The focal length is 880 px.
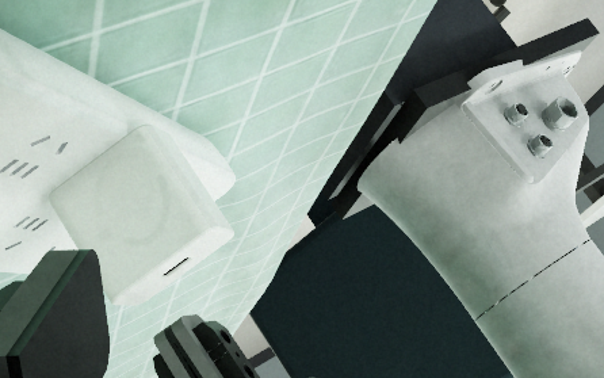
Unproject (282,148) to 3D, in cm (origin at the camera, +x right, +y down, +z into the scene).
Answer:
(-1.2, -2.5, 55.1)

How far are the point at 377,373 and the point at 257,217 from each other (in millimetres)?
747

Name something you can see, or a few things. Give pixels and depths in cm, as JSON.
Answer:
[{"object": "white adapter", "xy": [137, 178], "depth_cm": 33.9}]

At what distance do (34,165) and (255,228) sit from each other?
34.3 cm

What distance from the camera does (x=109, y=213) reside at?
1.114 ft

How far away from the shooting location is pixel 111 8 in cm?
32.2

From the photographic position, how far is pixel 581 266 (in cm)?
61.9

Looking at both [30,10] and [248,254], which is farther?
[248,254]

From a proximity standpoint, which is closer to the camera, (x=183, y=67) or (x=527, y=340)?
(x=183, y=67)

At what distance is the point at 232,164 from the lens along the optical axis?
52.1 cm

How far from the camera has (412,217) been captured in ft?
2.17

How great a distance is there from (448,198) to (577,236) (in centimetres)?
10.0

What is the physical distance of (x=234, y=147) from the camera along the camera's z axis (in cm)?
49.9

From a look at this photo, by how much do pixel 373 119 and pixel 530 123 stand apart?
125mm

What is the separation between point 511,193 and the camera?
62.3cm

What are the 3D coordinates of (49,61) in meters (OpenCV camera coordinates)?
(-0.086, -0.044, 0.311)

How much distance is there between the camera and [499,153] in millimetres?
625

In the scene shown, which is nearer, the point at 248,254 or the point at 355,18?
the point at 355,18
